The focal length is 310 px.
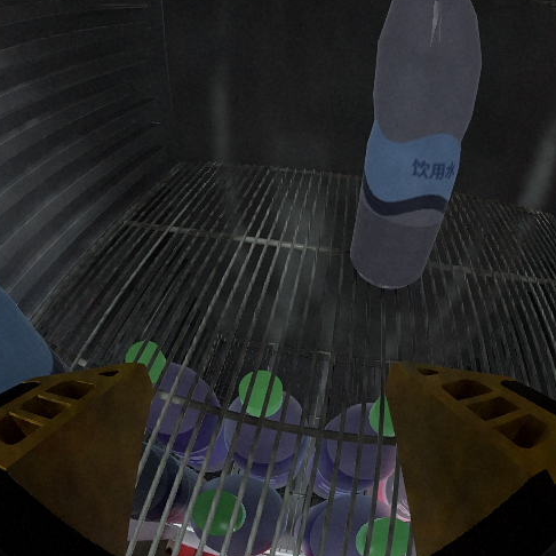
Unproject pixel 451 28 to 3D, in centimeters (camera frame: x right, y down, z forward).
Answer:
(7.6, -10.5, 8.7)

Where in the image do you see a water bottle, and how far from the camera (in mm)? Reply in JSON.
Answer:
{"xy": [408, 158], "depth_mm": 136}

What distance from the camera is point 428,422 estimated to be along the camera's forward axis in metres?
0.066

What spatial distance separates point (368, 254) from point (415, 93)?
10.2 centimetres

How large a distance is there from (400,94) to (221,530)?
25.7 cm

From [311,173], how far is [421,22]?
0.248 metres

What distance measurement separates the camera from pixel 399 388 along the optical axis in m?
0.084

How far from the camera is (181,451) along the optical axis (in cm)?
30.1

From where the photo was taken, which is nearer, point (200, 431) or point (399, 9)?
point (399, 9)

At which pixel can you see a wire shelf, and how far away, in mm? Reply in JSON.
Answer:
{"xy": [183, 400], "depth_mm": 152}

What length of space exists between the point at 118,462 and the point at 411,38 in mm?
188

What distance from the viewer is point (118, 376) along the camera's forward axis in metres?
0.076

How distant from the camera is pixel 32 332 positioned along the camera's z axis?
0.264 feet

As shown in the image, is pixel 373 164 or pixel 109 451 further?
pixel 373 164

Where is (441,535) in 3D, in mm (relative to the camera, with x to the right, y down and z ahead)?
(39, 65, 50)

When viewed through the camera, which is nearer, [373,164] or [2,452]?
[2,452]

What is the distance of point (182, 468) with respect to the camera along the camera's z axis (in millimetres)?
124

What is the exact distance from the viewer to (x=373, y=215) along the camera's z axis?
0.171 m

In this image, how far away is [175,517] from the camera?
25.9 centimetres
